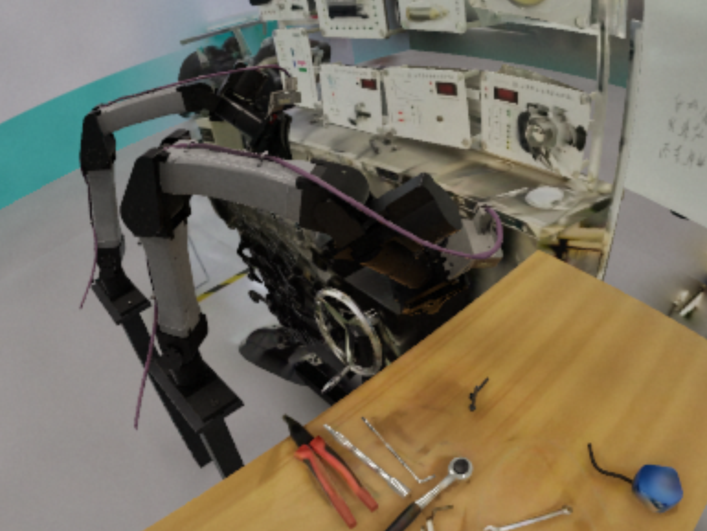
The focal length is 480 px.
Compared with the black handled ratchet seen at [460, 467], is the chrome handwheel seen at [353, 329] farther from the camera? yes
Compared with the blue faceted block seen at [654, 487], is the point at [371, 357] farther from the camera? yes
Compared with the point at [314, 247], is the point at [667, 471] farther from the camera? no
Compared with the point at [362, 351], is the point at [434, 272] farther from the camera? no
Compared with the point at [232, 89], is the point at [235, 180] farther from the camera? no
